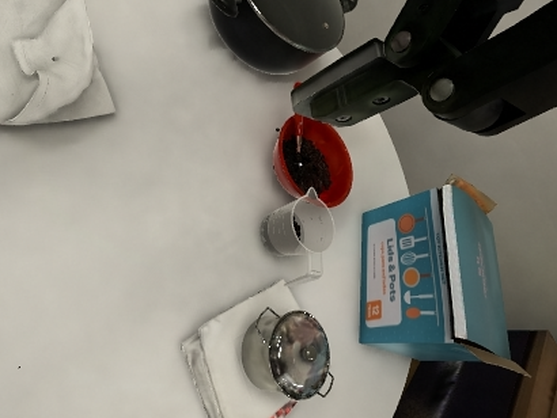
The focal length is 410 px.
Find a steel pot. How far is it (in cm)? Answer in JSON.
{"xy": [258, 339], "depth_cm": 50.2}
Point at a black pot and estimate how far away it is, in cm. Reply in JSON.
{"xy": [249, 34], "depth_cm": 65.5}
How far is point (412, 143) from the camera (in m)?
1.135
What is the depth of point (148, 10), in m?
0.641
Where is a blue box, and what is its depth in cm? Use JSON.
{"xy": [447, 235], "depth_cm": 60.2}
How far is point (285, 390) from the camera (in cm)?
46.8
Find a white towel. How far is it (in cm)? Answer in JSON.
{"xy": [23, 35], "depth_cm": 49.8}
